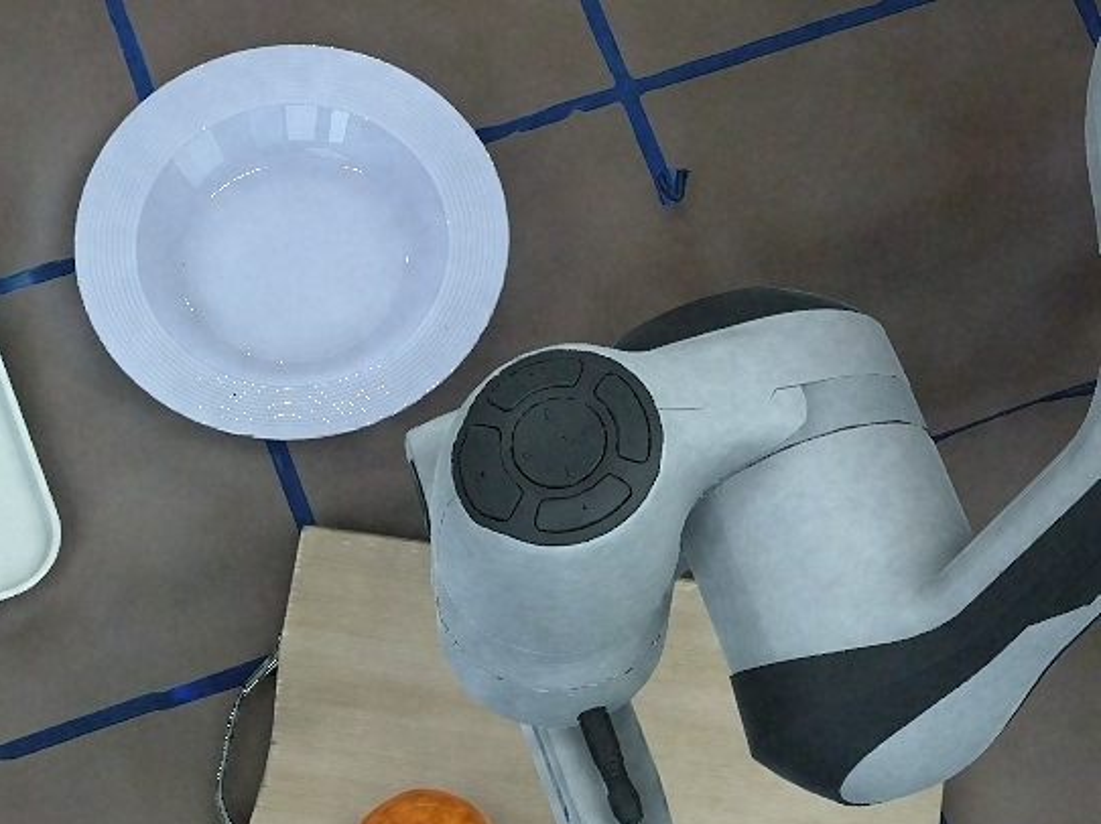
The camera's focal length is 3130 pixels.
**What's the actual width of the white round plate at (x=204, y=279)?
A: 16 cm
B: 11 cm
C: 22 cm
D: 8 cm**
C

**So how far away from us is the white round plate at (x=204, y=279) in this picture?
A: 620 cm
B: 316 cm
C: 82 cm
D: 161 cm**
D

